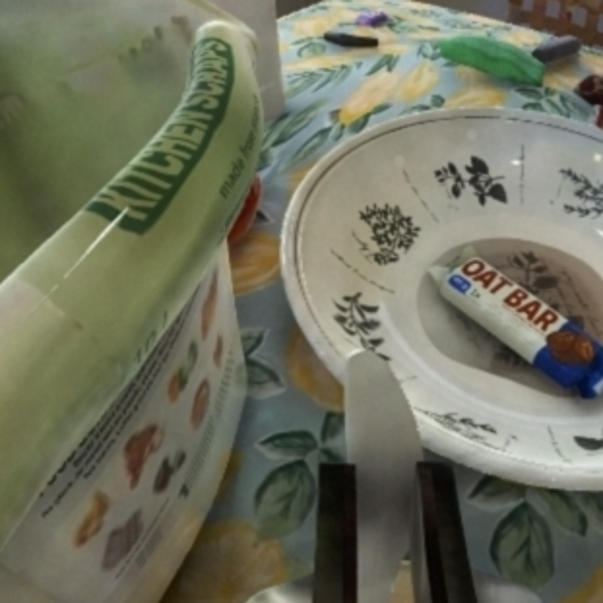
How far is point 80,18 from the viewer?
0.765ft

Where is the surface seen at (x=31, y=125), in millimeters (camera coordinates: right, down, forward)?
(-146, -95, 270)

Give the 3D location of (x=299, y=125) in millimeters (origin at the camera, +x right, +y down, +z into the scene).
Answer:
(-4, -184, 569)

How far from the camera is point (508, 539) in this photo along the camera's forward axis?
26.4 cm

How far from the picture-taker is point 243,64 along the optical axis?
18.8cm

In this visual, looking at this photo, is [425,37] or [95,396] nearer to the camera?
[95,396]

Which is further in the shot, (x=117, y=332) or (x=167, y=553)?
(x=167, y=553)

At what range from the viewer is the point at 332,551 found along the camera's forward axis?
0.084m

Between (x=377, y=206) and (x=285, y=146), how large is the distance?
0.168 metres

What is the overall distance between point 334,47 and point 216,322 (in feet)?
1.961

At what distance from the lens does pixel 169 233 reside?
137mm

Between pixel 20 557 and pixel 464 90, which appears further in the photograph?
pixel 464 90

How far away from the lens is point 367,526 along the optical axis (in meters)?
0.111

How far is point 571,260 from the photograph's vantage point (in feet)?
1.276

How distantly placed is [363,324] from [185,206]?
21.2 cm

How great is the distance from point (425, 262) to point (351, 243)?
0.056 metres

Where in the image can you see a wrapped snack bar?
(508, 322)

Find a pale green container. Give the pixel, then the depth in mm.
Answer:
(68, 262), 124 mm

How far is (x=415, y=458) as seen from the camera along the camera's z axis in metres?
0.100
